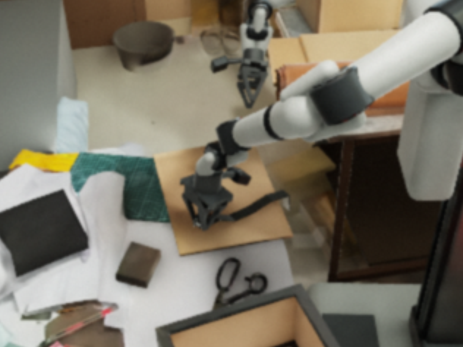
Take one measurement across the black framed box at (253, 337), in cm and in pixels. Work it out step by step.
Physical span ≈ 28.6 cm
Opposite edges: (156, 337), (334, 337)
Apparent span = 334 − 156 = 178 px
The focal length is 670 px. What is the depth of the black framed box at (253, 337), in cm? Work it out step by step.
Depth = focal length × physical span ÷ apparent span = 670 × 28.6 ÷ 178 = 107.7 cm
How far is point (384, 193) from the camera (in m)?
2.361
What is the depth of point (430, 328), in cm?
171.3
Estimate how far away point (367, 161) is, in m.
2.503
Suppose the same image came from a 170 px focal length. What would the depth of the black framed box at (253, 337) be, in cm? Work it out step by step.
Depth = focal length × physical span ÷ apparent span = 170 × 28.6 ÷ 178 = 27.3 cm
